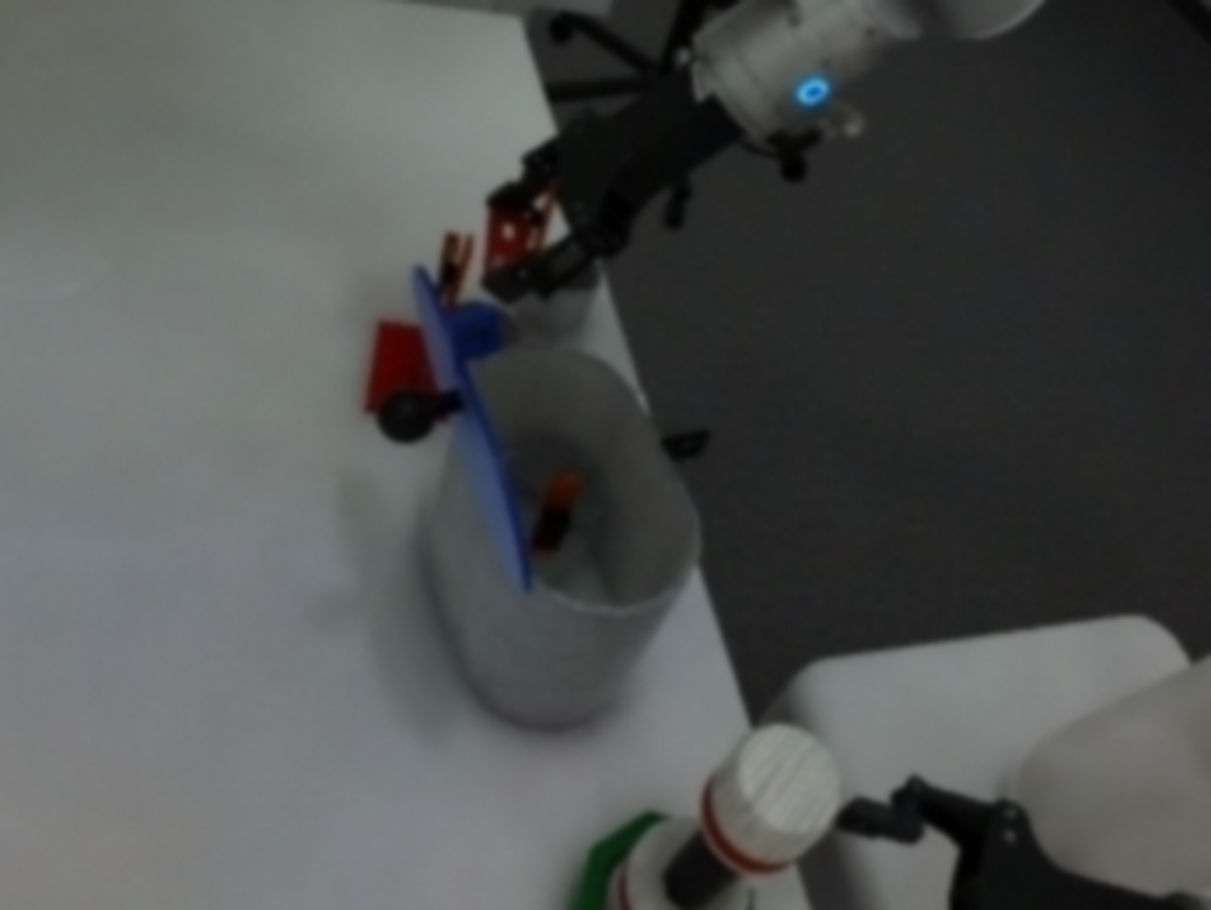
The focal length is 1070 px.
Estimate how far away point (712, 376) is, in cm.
178.7
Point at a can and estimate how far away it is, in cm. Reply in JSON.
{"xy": [589, 649], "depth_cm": 46.0}
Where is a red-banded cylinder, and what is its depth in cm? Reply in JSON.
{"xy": [705, 869], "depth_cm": 39.7}
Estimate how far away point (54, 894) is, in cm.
41.2
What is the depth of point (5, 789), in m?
0.430
